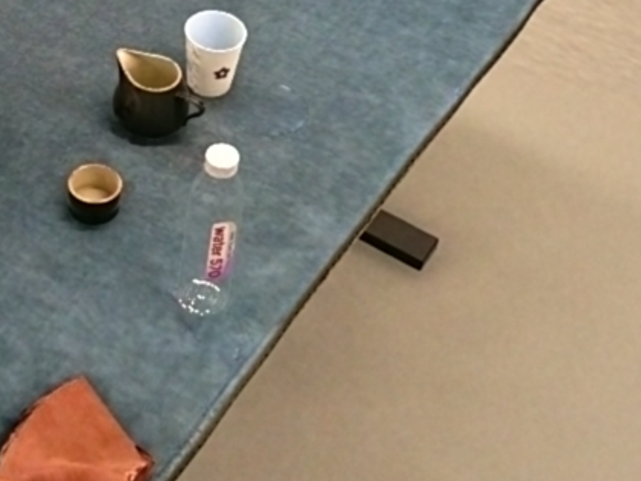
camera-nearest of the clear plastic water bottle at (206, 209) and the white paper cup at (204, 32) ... the clear plastic water bottle
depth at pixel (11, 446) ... 133cm
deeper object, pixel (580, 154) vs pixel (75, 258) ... pixel (580, 154)
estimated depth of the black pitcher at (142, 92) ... 159cm
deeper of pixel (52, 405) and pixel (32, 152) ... pixel (32, 152)
